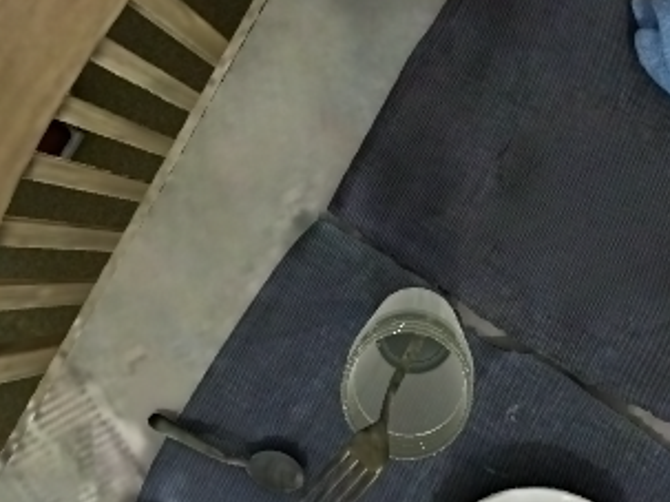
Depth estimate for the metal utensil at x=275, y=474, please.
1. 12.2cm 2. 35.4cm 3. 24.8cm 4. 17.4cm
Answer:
2
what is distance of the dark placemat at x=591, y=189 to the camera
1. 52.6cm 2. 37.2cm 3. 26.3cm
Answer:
3
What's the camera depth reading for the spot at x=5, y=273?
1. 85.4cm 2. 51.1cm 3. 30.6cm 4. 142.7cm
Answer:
4
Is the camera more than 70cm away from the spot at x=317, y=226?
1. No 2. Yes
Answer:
1
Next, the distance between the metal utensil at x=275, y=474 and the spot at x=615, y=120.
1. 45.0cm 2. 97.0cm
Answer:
1
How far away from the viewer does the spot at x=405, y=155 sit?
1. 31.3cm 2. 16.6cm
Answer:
1
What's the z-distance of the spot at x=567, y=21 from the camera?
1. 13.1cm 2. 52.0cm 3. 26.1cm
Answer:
3
